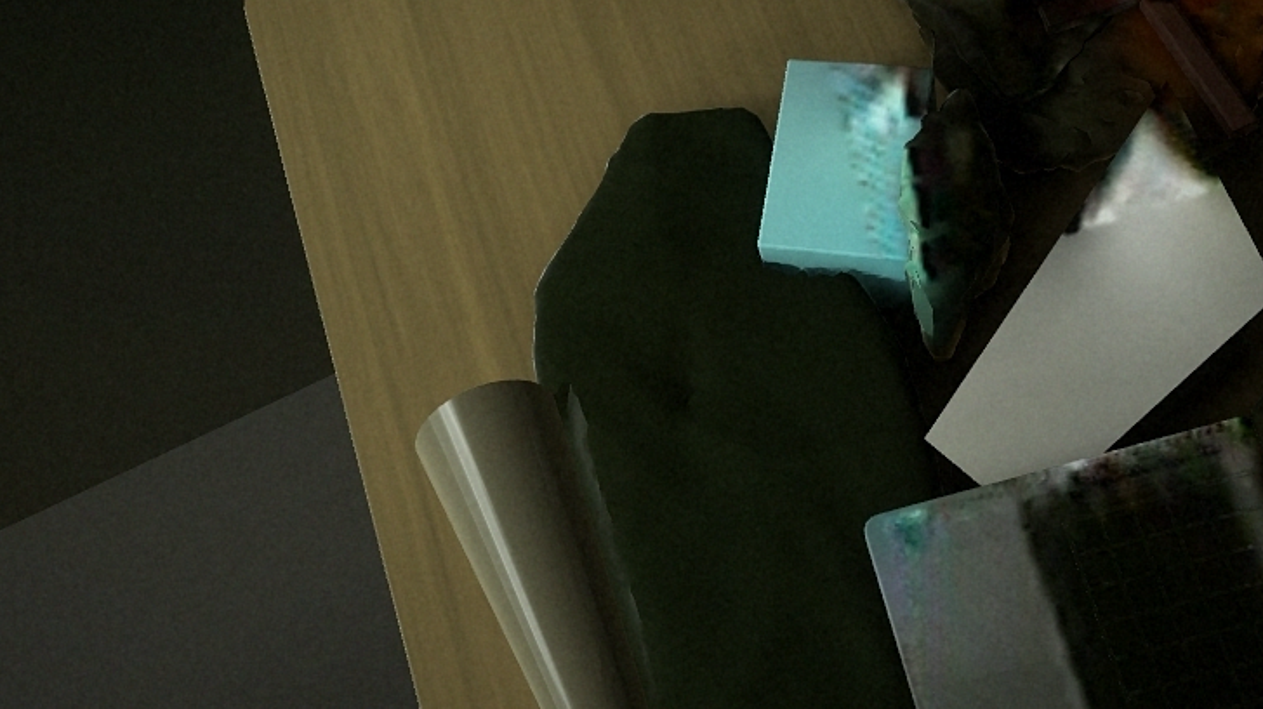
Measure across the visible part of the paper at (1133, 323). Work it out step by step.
Actual span ~ 11.2 cm
Opposite edges: (1043, 262), (1196, 366)
Span in pixels = sqrt((1196 - 1043)**2 + (366 - 262)**2) = 185 px
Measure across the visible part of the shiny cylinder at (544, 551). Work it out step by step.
Actual span ~ 7.7 cm
Opposite edges: (476, 573), (596, 536)
Span in pixels = sqrt((596 - 476)**2 + (573 - 536)**2) = 126 px
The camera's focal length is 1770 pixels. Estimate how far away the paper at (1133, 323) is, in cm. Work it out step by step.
Depth = focal length * actual span / span in pixels = 1770 * 11.2 / 185 = 107.2 cm
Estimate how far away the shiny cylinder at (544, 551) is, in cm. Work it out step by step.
Depth = focal length * actual span / span in pixels = 1770 * 7.7 / 126 = 108.2 cm
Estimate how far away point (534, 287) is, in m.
1.270
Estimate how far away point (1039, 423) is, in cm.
105.5
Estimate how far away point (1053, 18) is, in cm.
122.0
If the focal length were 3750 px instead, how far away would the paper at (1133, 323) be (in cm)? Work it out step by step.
Depth = focal length * actual span / span in pixels = 3750 * 11.2 / 185 = 227.0 cm
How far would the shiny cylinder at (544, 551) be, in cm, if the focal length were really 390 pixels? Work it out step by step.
Depth = focal length * actual span / span in pixels = 390 * 7.7 / 126 = 23.8 cm
